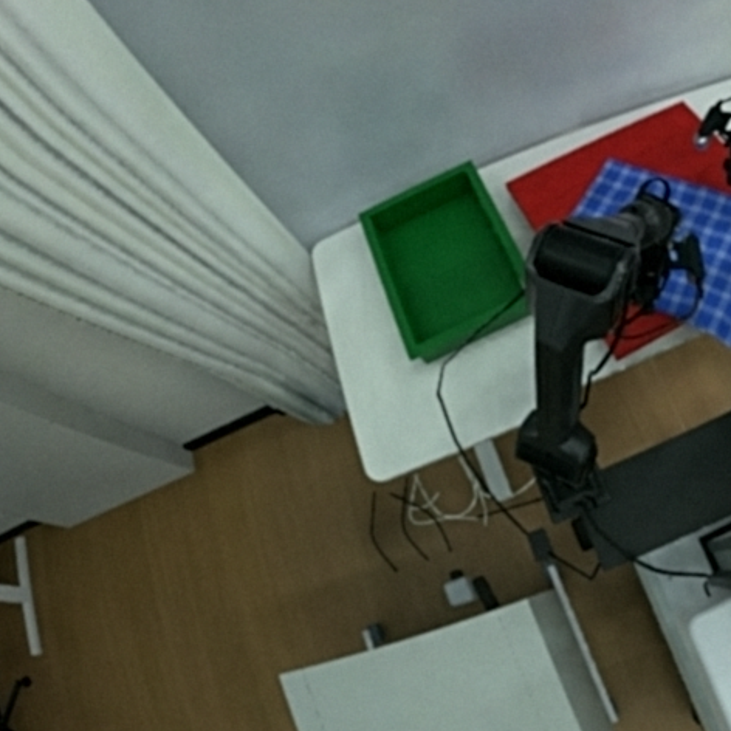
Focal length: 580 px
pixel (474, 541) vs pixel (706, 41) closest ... pixel (706, 41)
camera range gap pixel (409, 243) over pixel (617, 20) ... 31.9 cm
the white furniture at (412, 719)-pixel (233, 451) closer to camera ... the white furniture at (412, 719)
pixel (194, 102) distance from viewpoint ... 97.3 cm
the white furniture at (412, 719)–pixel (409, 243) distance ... 101.4 cm
